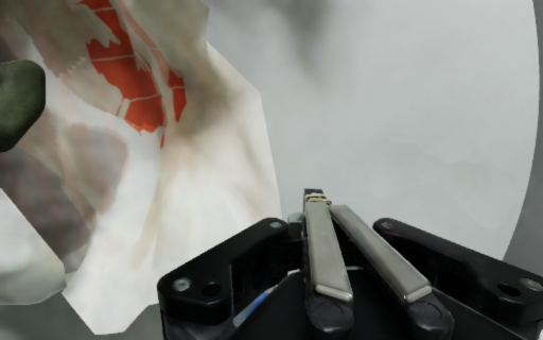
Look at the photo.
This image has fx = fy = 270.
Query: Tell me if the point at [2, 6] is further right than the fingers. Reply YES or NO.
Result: NO.
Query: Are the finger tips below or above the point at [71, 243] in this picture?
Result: Above.
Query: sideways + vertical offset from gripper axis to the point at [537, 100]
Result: Right 22.2 centimetres, then up 5.5 centimetres.
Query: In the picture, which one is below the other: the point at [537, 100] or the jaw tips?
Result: The jaw tips.
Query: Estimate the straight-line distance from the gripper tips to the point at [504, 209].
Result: About 25.2 centimetres.
